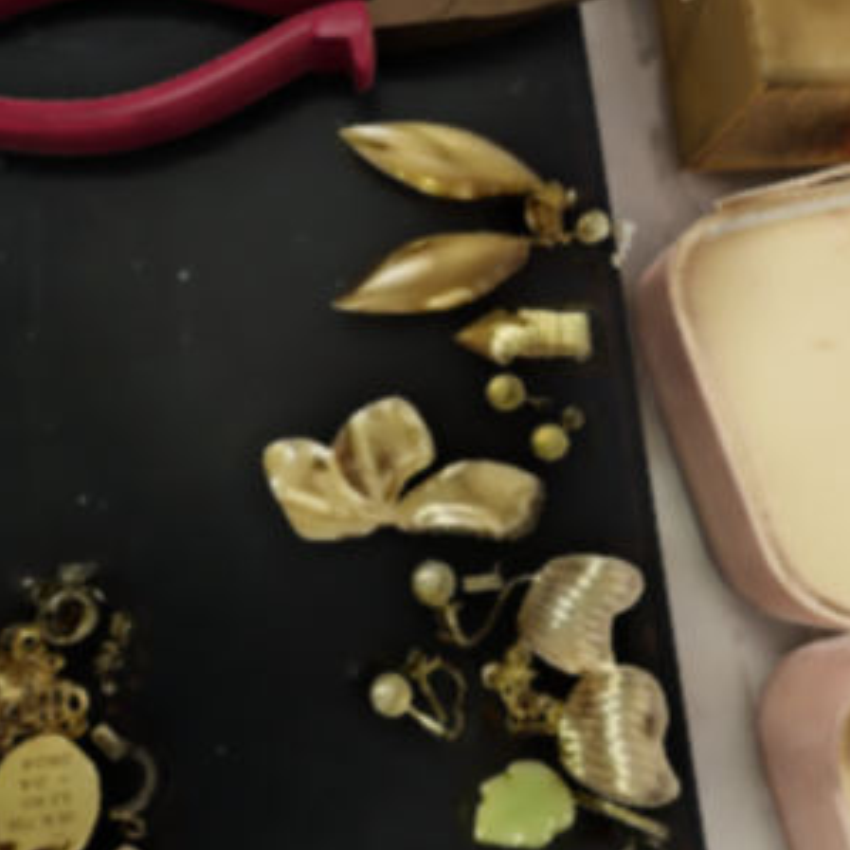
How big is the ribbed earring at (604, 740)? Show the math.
Actual size ≈ 2.1 cm
Endpoints: (560, 748), (664, 731)
Apparent size = √((664 − 560)² + (748 − 731)²) = 105 px
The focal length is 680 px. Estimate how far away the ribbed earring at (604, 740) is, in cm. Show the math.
Distance = focal length × actual size / apparent size = 680 × 2.1 / 105 = 13.6 cm
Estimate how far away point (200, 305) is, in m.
0.152
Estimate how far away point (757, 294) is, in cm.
17.2
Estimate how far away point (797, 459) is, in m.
0.162
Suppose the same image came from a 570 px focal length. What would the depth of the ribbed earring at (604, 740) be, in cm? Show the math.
Distance = focal length × actual size / apparent size = 570 × 2.1 / 105 = 11.4 cm
